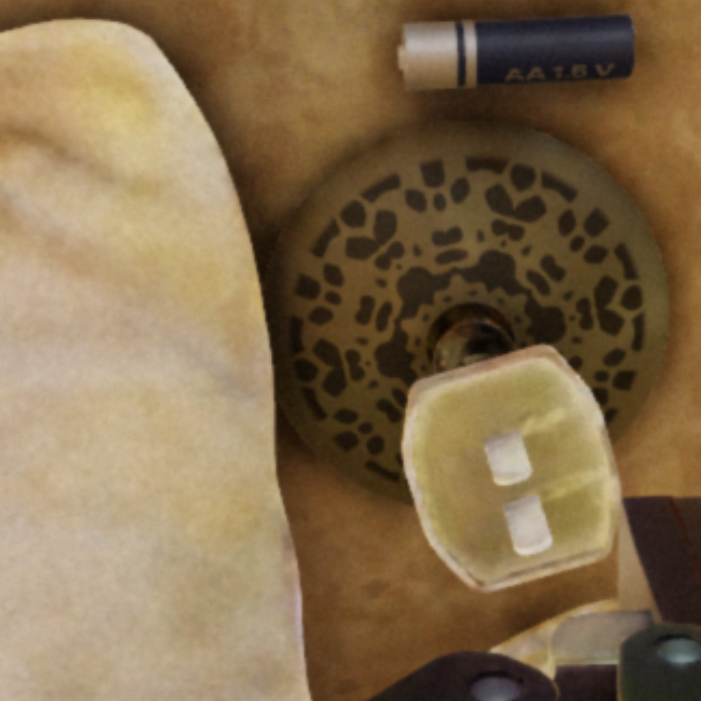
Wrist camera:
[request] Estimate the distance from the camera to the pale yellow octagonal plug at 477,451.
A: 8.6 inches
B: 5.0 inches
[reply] A
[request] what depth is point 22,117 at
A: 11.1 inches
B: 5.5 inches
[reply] A
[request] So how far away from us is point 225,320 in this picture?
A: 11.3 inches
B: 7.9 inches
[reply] A
